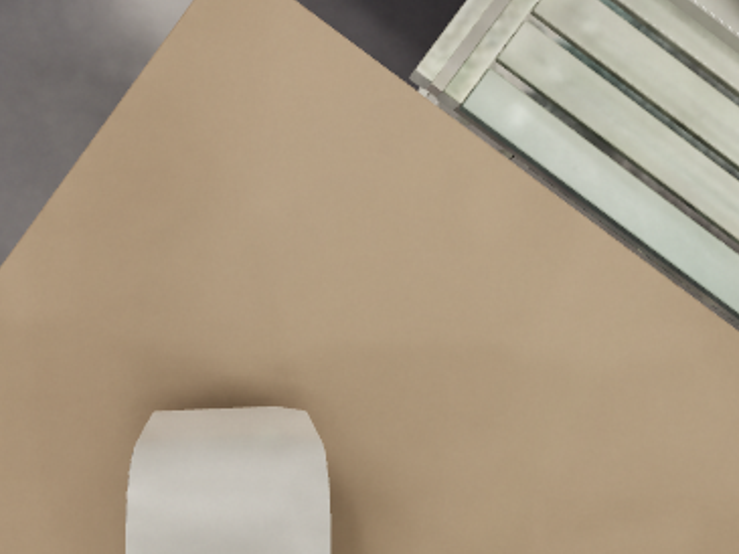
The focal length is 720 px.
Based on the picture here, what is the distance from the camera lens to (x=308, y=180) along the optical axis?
226 millimetres

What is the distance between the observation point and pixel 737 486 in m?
0.25

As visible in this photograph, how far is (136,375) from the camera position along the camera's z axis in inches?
8.72

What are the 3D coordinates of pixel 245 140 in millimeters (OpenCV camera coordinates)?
(-40, -43, 223)

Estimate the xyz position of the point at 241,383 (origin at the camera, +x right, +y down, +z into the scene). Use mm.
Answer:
(-42, 34, 226)

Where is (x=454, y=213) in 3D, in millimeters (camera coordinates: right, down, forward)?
(25, -20, 232)

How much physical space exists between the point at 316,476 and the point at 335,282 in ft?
0.25

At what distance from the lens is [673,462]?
24.4 centimetres

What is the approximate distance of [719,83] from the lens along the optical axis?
1.312ft

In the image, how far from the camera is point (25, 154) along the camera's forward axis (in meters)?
1.04

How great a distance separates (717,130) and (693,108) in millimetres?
17

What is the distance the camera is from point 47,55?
3.414 ft

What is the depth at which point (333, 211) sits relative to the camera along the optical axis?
227mm

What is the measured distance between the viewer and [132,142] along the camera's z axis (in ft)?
0.72
